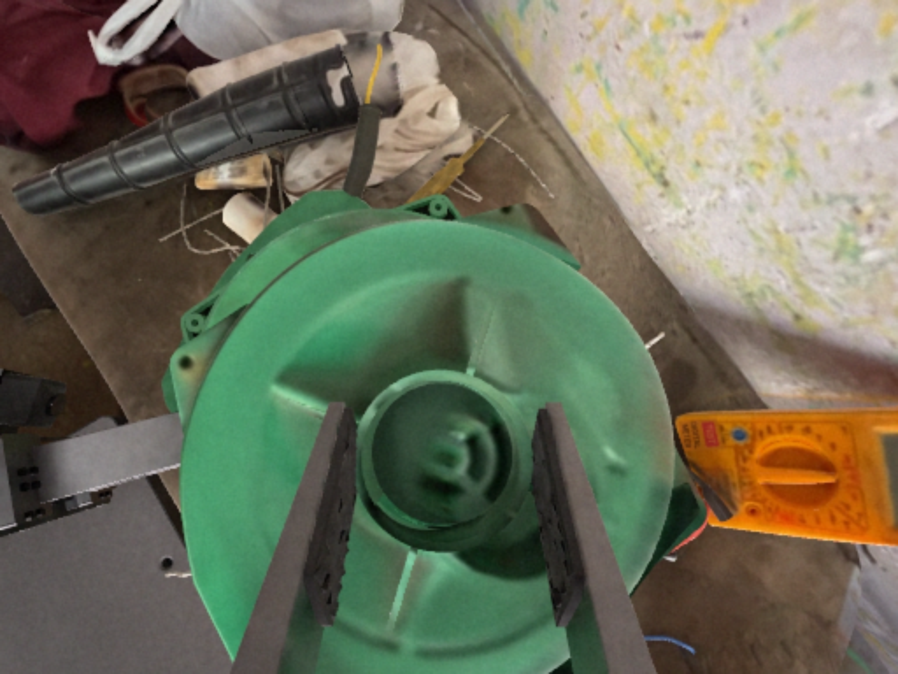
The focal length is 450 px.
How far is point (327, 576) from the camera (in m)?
0.092
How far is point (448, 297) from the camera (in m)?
0.142
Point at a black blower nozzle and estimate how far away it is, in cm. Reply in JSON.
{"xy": [267, 113], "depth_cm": 26.2}
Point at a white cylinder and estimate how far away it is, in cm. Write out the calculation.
Position in the image: (251, 215)
Endpoints: (233, 231), (258, 200)
Size in the image = √((258 − 233)² + (231 − 200)²) = 40 px
Physical size ≈ 2.7 cm
Depth = focal length × physical size ÷ size in the image = 450 × 2.7 ÷ 40 = 30.4 cm
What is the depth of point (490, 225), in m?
0.157
